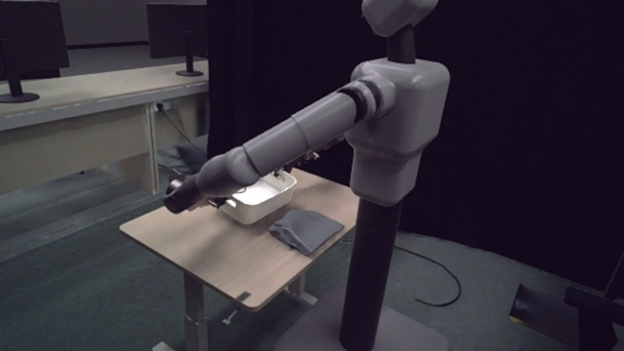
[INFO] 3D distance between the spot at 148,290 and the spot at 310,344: 3 ft.
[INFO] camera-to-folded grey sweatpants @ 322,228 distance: 5 ft.
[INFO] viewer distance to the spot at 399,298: 7 ft.
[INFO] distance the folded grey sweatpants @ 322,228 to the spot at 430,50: 4 ft.
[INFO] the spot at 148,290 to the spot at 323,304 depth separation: 1 ft.
